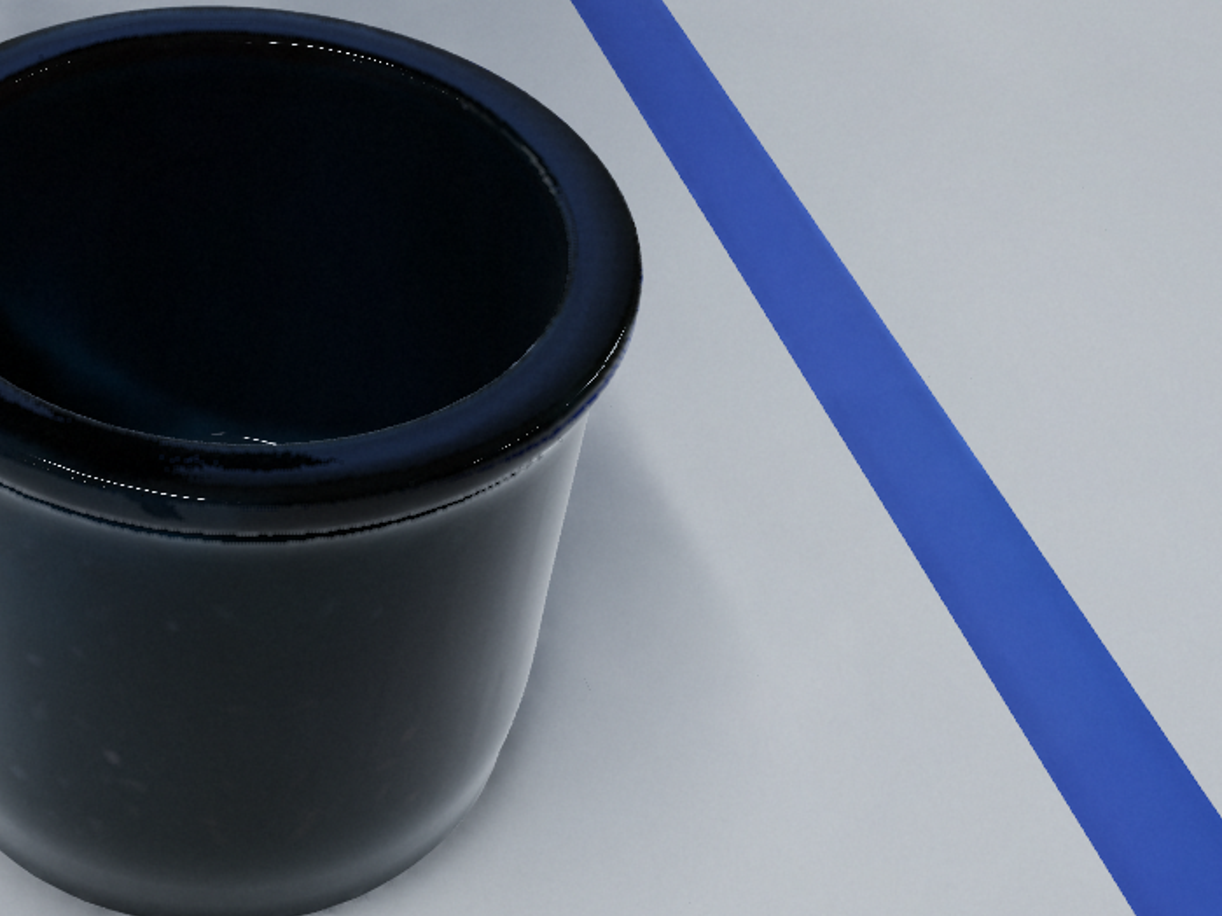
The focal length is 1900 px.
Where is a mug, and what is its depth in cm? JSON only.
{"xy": [263, 570], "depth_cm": 21.8}
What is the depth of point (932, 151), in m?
0.439
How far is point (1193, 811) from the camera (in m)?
0.302
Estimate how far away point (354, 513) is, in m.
0.210
